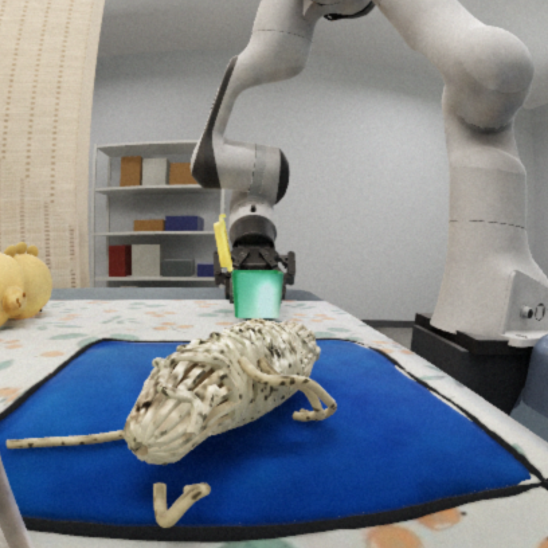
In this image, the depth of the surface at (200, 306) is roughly 608 millimeters.
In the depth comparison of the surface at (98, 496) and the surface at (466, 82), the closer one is the surface at (98, 496).
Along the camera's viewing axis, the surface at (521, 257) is 406 millimeters out.
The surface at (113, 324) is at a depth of 451 millimeters.
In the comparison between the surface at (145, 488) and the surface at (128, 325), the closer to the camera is the surface at (145, 488).
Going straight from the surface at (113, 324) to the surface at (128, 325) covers 23 millimeters.
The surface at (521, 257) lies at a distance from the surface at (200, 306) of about 481 millimeters.
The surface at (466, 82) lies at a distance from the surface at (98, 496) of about 502 millimeters.
